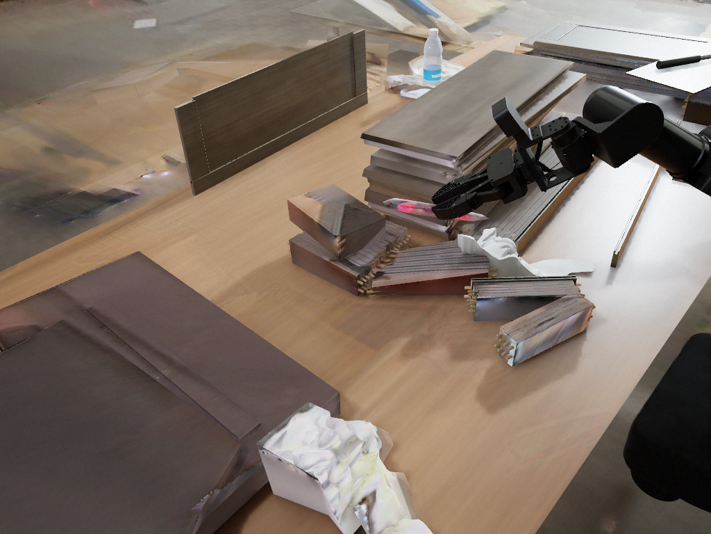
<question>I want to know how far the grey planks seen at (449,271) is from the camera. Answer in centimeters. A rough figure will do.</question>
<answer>131cm</answer>
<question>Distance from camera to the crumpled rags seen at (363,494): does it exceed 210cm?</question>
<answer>No</answer>
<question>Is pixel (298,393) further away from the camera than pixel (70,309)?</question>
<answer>No</answer>
